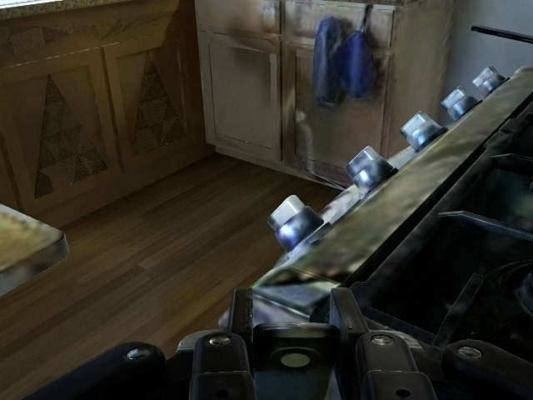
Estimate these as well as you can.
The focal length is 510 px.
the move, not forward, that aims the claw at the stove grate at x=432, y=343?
Right 8.8cm; down 6.7cm.
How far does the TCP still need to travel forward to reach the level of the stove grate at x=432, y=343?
12.0cm.
